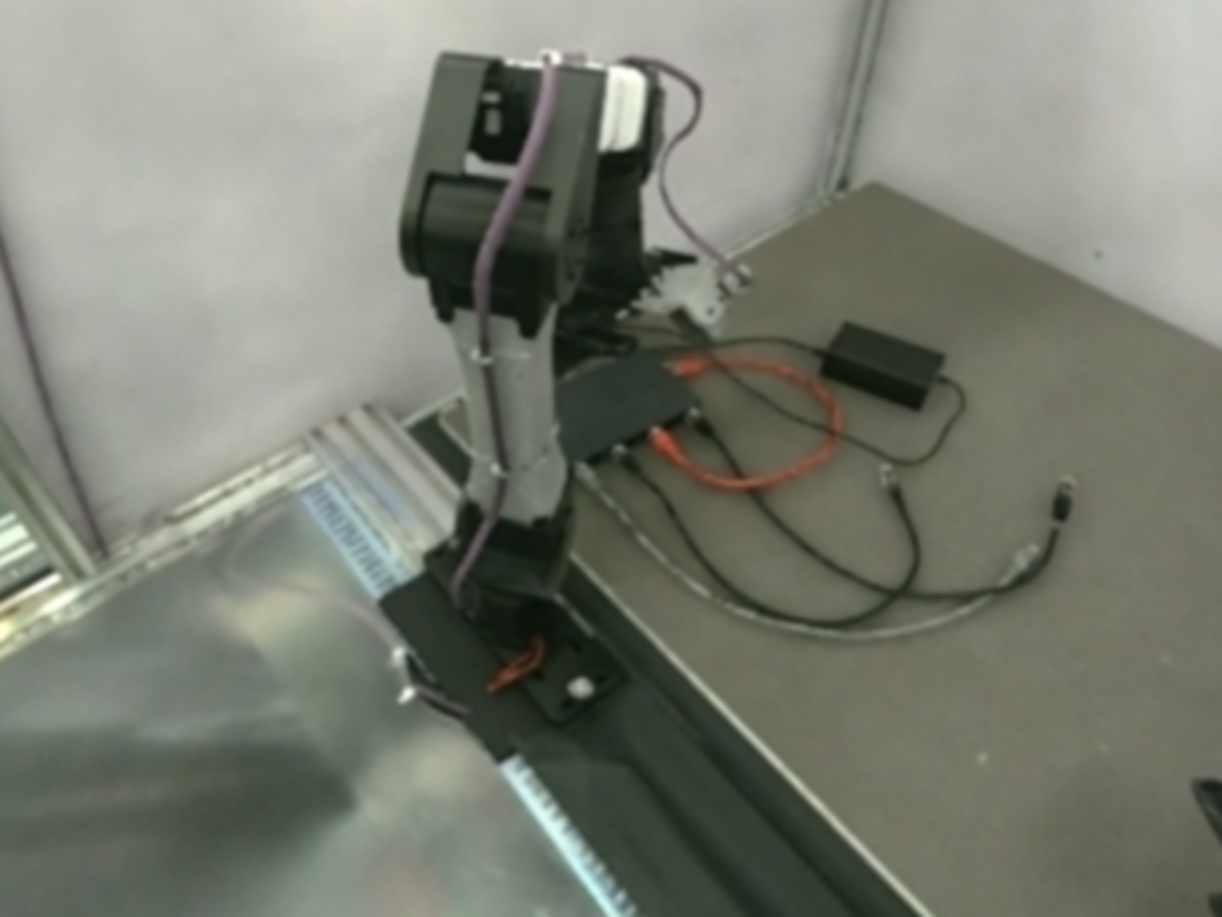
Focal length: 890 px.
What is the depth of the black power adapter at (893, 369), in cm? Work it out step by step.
Physical size ≈ 10.8 cm
Edge pixels: (828, 347), (935, 384)
Size in the image = sqrt((935 - 828)^2 + (384 - 347)^2) = 113 px
Depth = focal length * physical size / size in the image = 890 * 10.8 / 113 = 85.1 cm
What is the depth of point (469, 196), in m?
0.47
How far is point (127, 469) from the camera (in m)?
0.81
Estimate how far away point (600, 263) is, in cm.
76.0
